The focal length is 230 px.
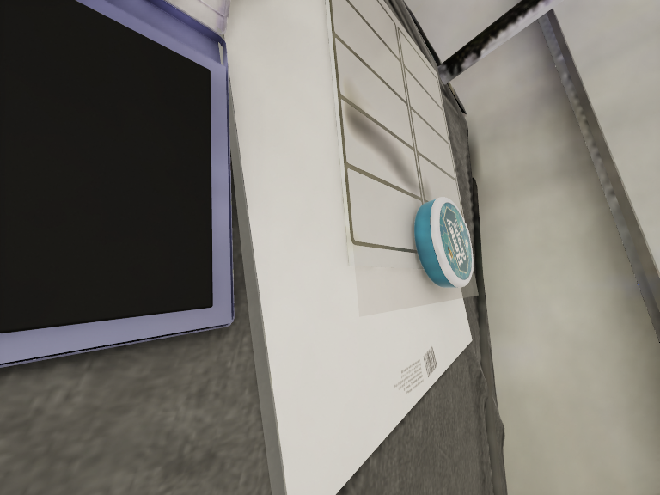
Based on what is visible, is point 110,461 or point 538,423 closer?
point 110,461

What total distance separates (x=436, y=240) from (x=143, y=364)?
6.74 inches

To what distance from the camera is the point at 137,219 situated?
6.7 centimetres

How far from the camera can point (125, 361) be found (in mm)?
63

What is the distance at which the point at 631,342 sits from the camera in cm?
20.7

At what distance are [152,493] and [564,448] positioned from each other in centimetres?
32.7

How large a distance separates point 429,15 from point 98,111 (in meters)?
0.84

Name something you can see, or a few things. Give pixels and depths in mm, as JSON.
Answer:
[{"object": "white rectangular slab", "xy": [384, 105], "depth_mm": 195}]

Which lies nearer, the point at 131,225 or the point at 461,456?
the point at 131,225

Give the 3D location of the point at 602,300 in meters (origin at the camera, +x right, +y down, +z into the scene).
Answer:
(0.268, 0.052, 0.227)

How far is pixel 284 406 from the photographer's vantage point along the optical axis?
0.09 metres

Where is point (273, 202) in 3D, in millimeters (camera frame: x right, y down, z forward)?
(-26, -21, 106)

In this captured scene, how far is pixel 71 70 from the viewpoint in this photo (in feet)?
0.21

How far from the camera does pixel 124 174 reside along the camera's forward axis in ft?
0.22

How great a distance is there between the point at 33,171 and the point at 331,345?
0.369 ft

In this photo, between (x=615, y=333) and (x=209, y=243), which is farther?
(x=615, y=333)

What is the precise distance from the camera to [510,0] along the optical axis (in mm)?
429

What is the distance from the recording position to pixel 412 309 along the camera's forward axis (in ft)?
0.56
